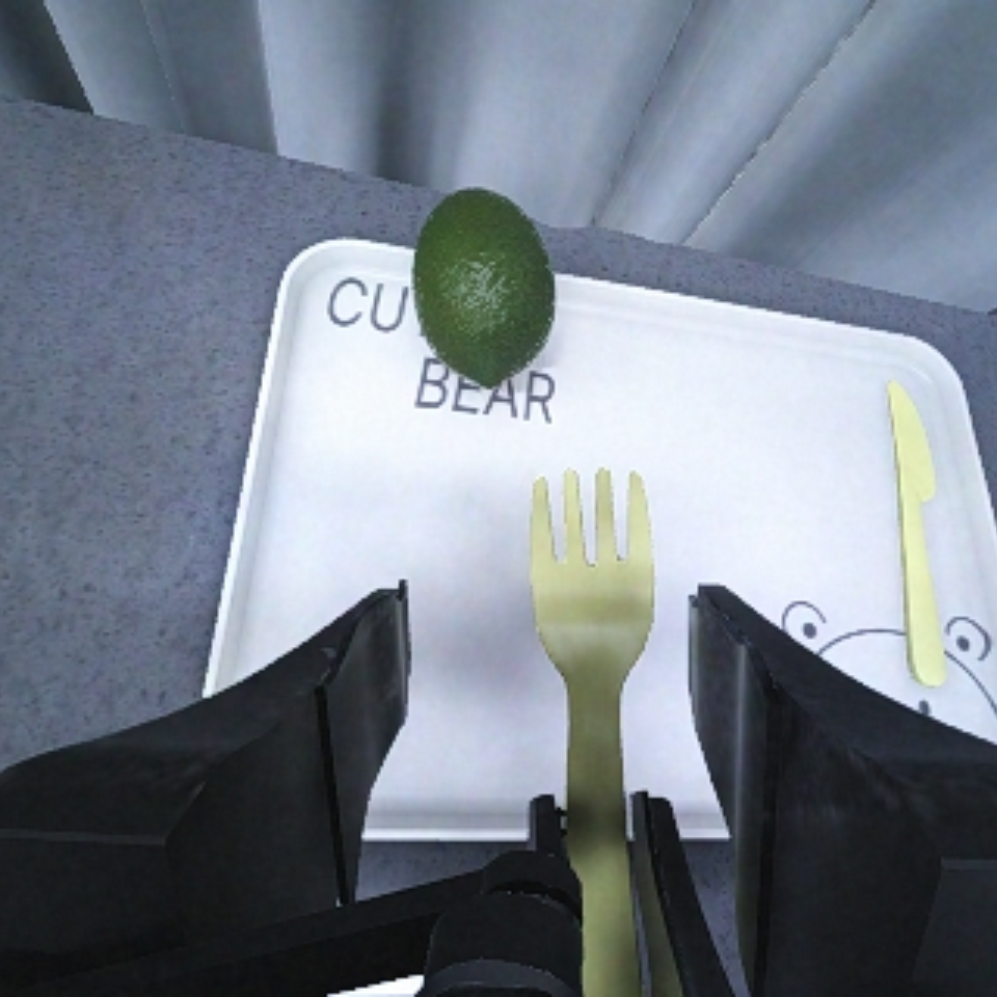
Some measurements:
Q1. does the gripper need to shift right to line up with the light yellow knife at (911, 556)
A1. yep

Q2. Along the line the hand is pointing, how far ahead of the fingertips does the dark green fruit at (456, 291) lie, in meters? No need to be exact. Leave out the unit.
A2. 0.18

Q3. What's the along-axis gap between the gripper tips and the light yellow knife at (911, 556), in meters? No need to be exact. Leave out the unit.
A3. 0.21

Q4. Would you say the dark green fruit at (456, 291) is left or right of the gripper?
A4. left

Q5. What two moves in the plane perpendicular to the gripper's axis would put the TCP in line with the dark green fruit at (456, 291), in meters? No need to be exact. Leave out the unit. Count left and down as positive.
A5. (0.04, -0.05)

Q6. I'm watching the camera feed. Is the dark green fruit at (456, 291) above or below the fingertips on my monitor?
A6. above

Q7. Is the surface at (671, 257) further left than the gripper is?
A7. nope

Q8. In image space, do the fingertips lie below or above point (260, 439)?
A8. below

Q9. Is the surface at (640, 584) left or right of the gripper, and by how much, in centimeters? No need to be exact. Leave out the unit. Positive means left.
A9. -2

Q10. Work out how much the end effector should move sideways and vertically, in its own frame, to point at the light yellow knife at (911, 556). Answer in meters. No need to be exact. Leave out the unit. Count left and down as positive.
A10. (-0.18, 0.09)

